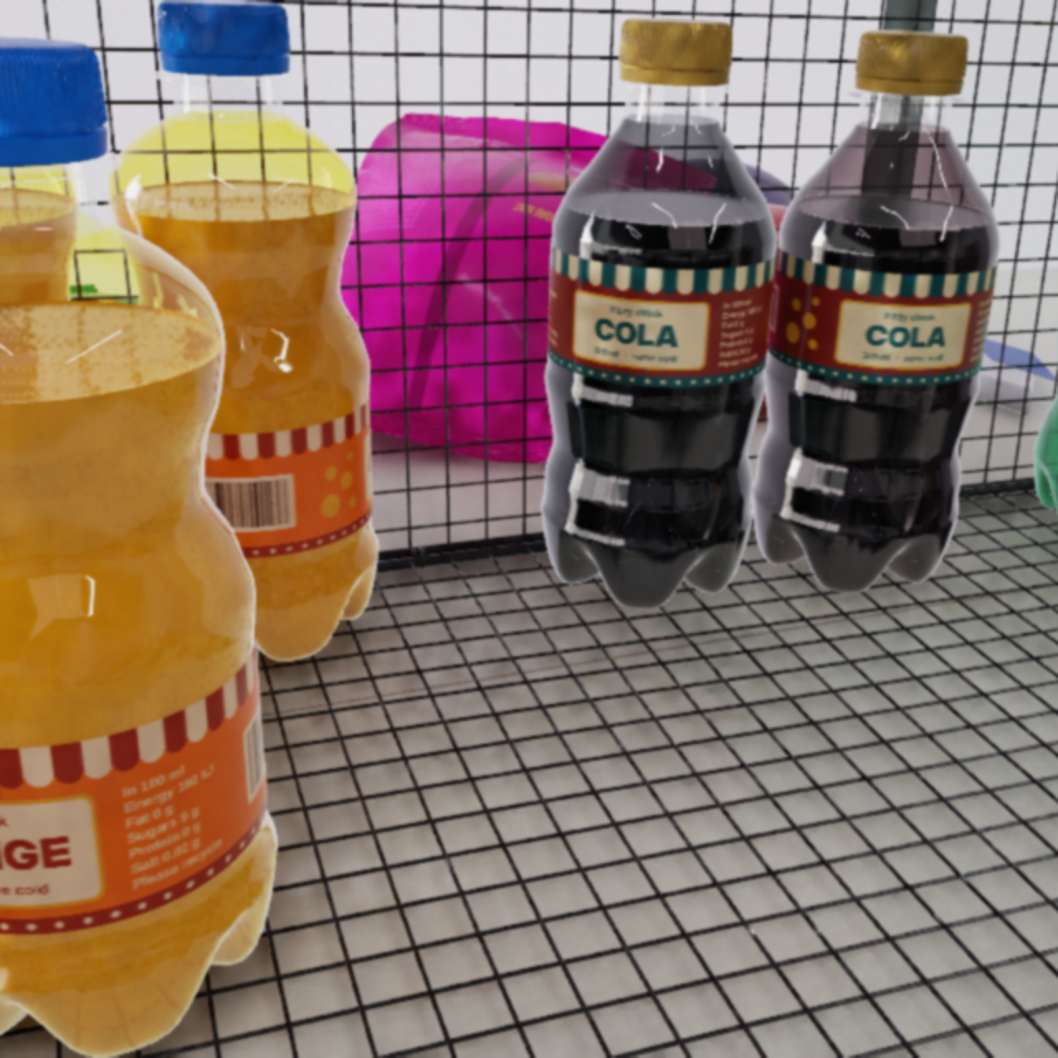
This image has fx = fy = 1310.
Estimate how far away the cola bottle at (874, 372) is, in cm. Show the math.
Physical size: about 13.9 cm
Endpoints: (852, 593), (904, 94)
Size in the image = sqrt((904 - 852)^2 + (593 - 94)^2) = 502 px
Distance = focal length * physical size / size in the image = 1310 * 13.9 / 502 = 36.3 cm
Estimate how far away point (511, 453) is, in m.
0.492
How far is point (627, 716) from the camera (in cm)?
32.9
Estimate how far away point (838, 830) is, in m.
0.289
